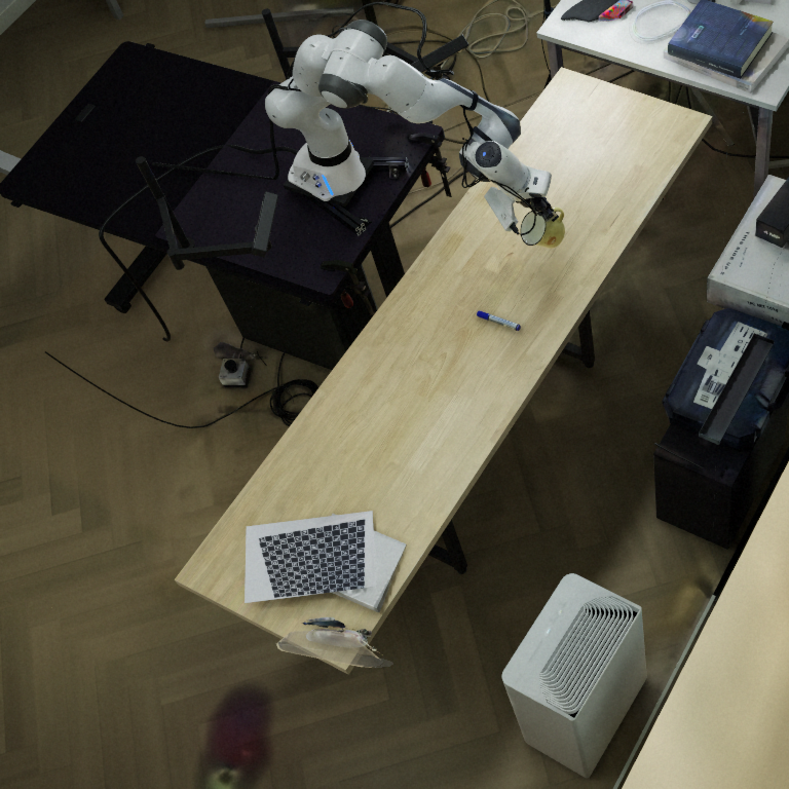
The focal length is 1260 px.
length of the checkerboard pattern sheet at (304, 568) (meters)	0.3
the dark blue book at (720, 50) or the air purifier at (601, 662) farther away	dark blue book
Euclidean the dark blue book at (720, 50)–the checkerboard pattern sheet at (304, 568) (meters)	1.9
